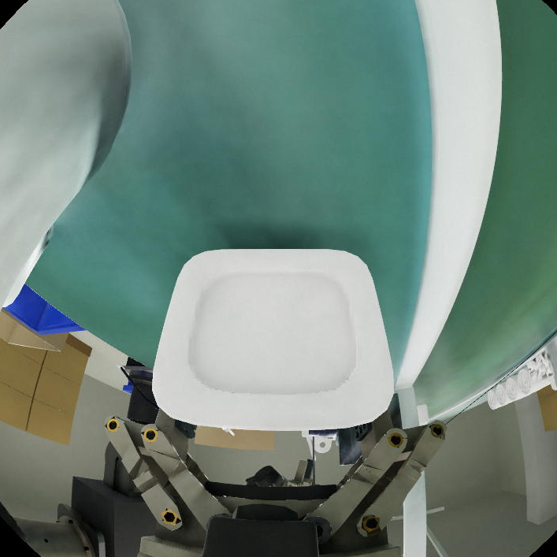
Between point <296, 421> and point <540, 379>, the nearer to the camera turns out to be point <296, 421>.
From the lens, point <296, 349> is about 9.4 cm away.
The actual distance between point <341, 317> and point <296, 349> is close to 2.3 cm.
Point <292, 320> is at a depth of 10.1 cm.
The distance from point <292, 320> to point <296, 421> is 4.0 cm.
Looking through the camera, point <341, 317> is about 10.2 cm away.
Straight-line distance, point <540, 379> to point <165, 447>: 93.0 cm.
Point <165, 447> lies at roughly 7.4 cm from the camera.
